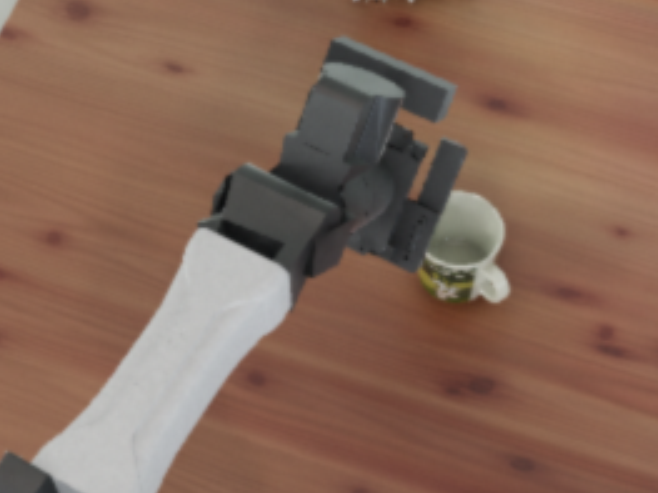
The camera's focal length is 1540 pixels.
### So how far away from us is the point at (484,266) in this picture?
1.373 m

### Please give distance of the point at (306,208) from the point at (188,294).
0.092 m

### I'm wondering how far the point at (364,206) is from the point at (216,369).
0.186 m

